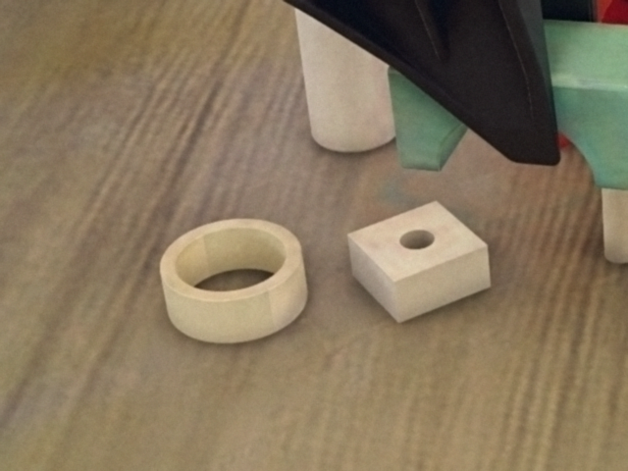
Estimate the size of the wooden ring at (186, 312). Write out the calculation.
Physical size: about 4.0 cm
Edges: (163, 293), (304, 268)
Size in the image = sqrt((304 - 163)^2 + (293 - 268)^2) = 143 px
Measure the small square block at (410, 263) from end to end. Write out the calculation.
Physical size: about 3.6 cm
Edges: (361, 283), (477, 237)
Size in the image = sqrt((477 - 361)^2 + (283 - 237)^2) = 125 px
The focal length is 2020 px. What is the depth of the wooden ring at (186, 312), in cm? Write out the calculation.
Depth = focal length * physical size / size in the image = 2020 * 4.0 / 143 = 56.5 cm
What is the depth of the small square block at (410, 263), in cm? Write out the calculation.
Depth = focal length * physical size / size in the image = 2020 * 3.6 / 125 = 58.2 cm
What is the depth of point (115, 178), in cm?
64.2
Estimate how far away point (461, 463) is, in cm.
50.8
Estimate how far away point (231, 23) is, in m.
0.721
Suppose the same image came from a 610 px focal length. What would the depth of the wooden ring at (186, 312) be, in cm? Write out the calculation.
Depth = focal length * physical size / size in the image = 610 * 4.0 / 143 = 17.1 cm
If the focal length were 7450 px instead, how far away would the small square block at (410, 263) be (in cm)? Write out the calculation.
Depth = focal length * physical size / size in the image = 7450 * 3.6 / 125 = 214.6 cm
